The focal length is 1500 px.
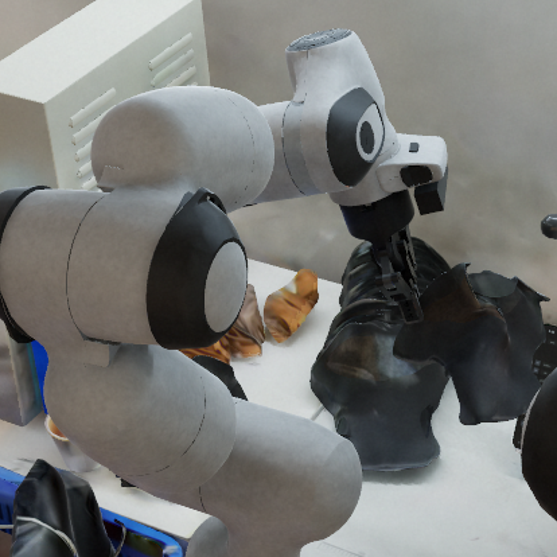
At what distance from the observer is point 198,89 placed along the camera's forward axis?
1.203 meters

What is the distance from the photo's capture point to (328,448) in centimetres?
133.0

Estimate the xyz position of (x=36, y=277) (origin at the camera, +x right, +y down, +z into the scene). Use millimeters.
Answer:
(-176, -1, 1101)

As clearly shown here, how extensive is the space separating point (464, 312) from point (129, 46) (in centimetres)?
53.5

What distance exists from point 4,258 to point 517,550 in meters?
0.847

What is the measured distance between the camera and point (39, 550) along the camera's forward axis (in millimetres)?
1671

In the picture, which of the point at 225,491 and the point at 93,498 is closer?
the point at 225,491

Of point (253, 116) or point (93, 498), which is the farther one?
point (93, 498)

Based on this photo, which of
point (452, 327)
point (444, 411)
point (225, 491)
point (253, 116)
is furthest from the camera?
point (444, 411)

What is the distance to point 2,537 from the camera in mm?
1837

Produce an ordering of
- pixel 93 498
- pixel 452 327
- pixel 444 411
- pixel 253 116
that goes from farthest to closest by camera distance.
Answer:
pixel 444 411 → pixel 93 498 → pixel 452 327 → pixel 253 116

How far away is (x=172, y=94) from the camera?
116.7cm

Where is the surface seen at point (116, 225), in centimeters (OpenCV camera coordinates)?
(-11.7, -3.8, 108.6)

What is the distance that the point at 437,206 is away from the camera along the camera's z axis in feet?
5.037

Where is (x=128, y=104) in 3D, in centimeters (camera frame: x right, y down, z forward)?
(-11.5, -13.3, 114.9)

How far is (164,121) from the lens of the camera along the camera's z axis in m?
1.134

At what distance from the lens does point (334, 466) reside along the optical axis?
1.323m

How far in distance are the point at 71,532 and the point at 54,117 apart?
47.5cm

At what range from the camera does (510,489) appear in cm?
181.4

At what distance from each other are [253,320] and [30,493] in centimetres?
48.5

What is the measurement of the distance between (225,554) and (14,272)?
420 mm

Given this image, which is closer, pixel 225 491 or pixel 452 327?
pixel 225 491

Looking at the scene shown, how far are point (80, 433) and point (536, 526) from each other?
31.12 inches
